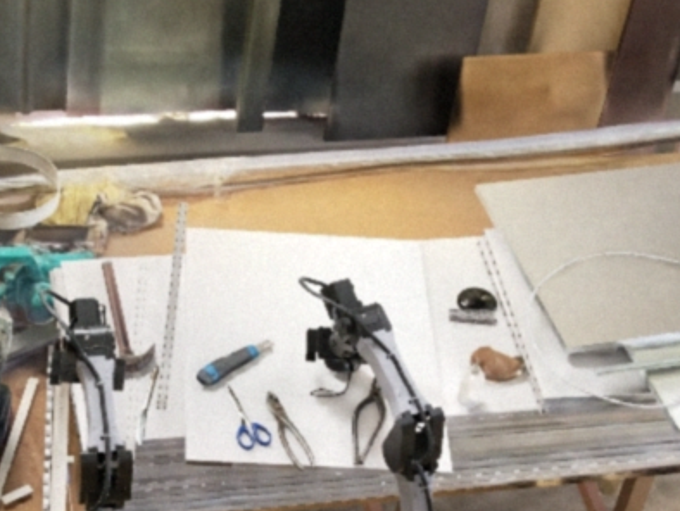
The spot at (420, 45) is farther from the camera than the board at (627, 244) by 0.9 metres.
Straight-line distance, the spot at (656, 94) to the board at (627, 244): 1.2 metres.
The spot at (667, 33) lies at roughly 5.2 metres from the camera.
The spot at (282, 54) is at a depth of 5.1 metres.
Of the spot at (656, 94) and the spot at (270, 353), the more distant from the viewpoint is the spot at (656, 94).
Along the camera's viewing axis, the spot at (518, 389) is 4.0 metres out.
